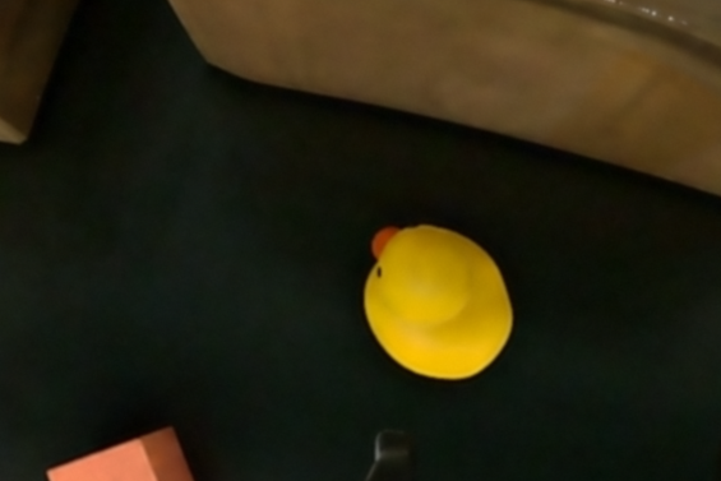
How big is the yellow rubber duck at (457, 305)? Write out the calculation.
Physical size ≈ 4.7 cm
Opposite edges: (365, 290), (511, 314)
Size in pixels = √((511 - 365)² + (314 - 290)²) = 148 px
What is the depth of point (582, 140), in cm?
19.9
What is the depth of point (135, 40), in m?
0.216
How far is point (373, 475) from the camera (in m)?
0.095
